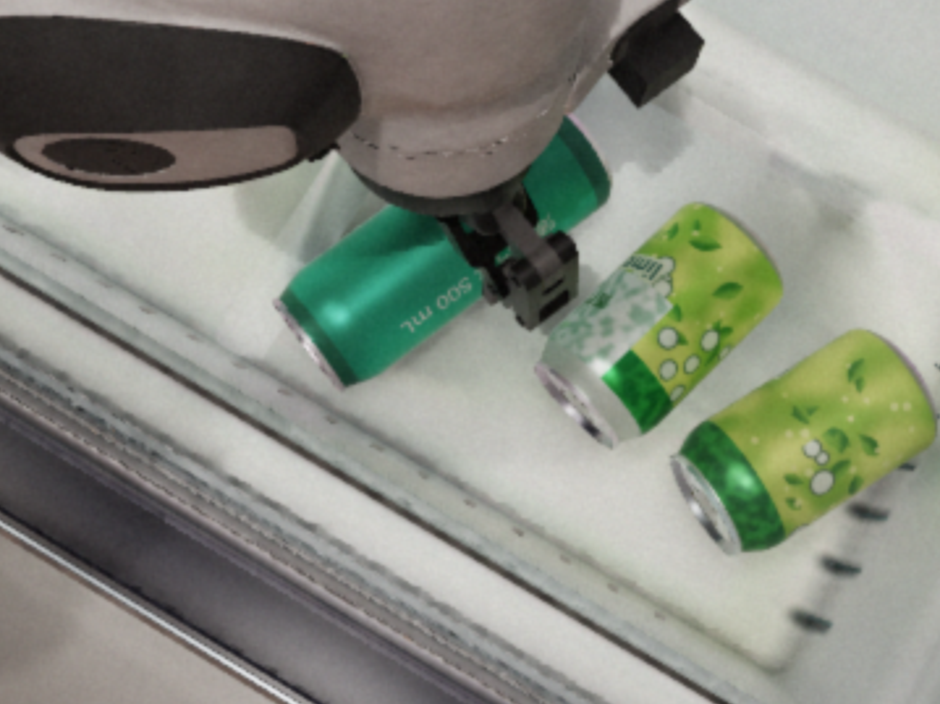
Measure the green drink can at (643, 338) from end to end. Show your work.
Actual size: about 12.5 cm
Endpoints: (568, 414), (752, 230)
Apparent size = sqrt((752 - 568)^2 + (414 - 230)^2) = 260 px
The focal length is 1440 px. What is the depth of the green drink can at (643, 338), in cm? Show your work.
Depth = focal length * actual size / apparent size = 1440 * 12.5 / 260 = 69.2 cm
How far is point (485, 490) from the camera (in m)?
0.695
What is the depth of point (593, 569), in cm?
68.5
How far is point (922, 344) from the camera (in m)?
0.723
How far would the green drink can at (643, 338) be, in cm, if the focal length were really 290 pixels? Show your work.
Depth = focal length * actual size / apparent size = 290 * 12.5 / 260 = 13.9 cm
